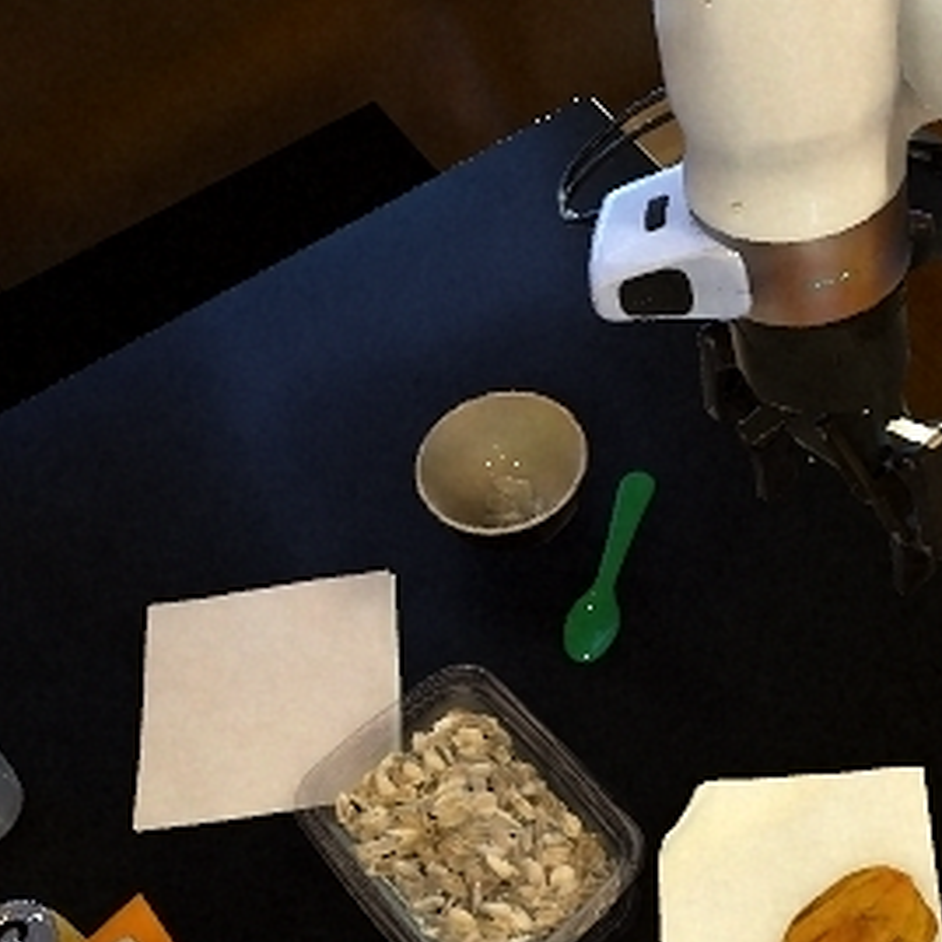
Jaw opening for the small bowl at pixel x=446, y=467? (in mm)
111 millimeters
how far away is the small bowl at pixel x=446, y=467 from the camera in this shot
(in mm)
1143 millimeters
